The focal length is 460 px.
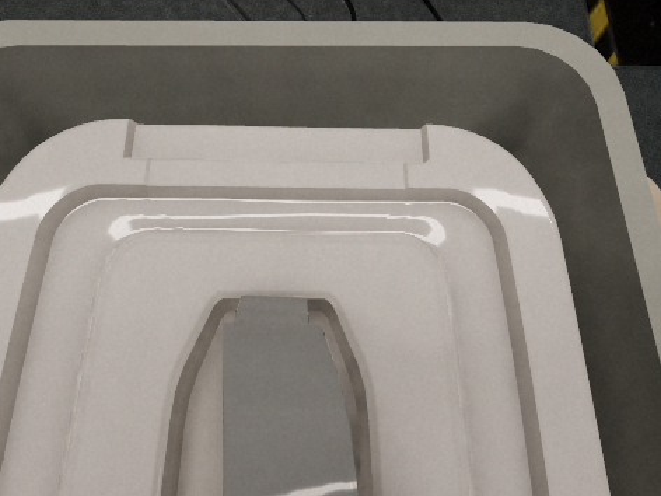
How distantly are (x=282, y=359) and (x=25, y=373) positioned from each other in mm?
74

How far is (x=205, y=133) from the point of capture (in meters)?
0.143

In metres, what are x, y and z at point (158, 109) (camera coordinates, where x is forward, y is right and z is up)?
(0.212, -0.080, 0.064)

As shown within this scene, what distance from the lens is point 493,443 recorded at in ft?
0.398

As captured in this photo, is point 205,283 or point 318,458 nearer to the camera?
point 318,458

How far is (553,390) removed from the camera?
0.121 m

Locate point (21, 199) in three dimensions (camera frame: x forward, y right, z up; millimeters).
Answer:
(131, -89, 14)

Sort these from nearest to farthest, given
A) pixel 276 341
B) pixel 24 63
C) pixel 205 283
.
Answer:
pixel 276 341
pixel 205 283
pixel 24 63

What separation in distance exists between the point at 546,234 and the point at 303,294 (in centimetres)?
7.4

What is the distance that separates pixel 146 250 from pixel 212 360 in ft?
0.119

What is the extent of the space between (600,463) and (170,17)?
4.234 ft

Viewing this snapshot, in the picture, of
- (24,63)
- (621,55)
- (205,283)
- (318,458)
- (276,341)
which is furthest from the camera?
(621,55)

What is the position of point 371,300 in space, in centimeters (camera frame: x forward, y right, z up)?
(12.7, 1.1, -1.5)

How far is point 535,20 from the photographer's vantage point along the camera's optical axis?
47.03 inches

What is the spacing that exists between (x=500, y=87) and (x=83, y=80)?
182 mm

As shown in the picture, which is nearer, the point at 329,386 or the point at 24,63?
the point at 329,386

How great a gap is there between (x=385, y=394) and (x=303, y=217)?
0.183 ft

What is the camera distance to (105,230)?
135 mm

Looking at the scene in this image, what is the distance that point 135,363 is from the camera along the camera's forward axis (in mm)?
119

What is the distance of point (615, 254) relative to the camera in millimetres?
170

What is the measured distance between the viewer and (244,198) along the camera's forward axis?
0.139 meters

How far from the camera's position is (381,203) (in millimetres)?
142

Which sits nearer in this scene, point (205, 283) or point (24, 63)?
point (205, 283)
